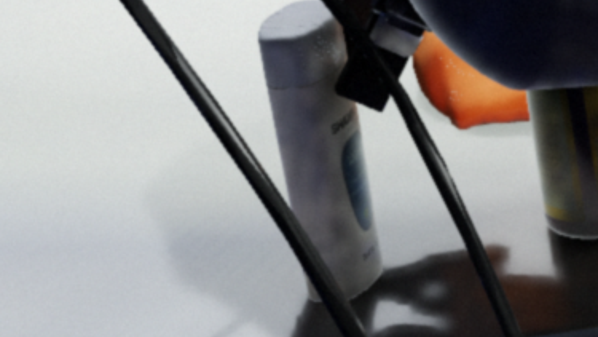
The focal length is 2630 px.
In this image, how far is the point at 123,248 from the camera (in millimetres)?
1183

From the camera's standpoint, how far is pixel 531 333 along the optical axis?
102.2 centimetres

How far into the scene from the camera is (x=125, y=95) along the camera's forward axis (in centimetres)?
139.2

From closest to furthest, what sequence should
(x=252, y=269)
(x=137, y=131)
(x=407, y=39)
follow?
(x=407, y=39) → (x=252, y=269) → (x=137, y=131)

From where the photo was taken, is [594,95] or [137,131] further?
[137,131]

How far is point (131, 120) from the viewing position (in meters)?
1.35

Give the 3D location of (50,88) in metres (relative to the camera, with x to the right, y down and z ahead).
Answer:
(-0.135, -0.043, 1.425)

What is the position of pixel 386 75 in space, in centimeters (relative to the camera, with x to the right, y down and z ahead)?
(2.2, -2.3, 65.6)

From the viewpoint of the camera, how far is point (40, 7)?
1.58 meters

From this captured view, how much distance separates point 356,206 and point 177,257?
11.6 centimetres

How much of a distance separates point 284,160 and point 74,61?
0.42 meters

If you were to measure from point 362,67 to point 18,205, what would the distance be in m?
0.27

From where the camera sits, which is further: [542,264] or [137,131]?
[137,131]

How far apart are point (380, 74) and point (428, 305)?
0.42 metres

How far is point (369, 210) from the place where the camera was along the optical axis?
1.09 m

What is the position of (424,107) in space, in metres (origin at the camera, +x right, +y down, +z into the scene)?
(0.062, -0.030, 1.289)

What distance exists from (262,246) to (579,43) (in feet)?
1.66

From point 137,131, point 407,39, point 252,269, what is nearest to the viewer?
point 407,39

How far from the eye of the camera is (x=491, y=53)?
67.2 cm

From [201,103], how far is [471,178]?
1.819 feet

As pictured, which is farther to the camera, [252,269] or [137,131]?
[137,131]

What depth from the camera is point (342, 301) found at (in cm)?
62.3

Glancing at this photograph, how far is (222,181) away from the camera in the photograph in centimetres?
124.2
